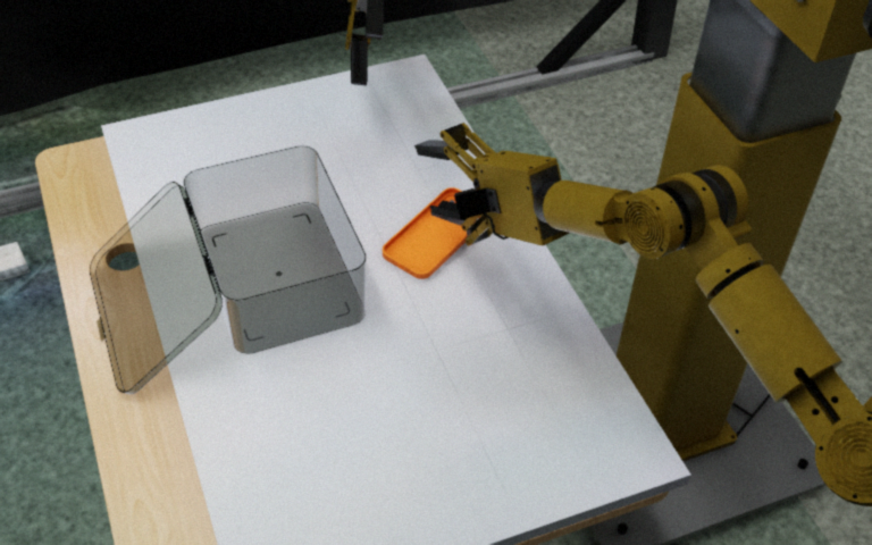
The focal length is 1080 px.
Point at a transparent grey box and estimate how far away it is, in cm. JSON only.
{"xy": [279, 294], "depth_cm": 120.6}
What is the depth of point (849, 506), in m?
1.860
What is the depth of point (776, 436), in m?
1.919
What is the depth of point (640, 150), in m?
2.487
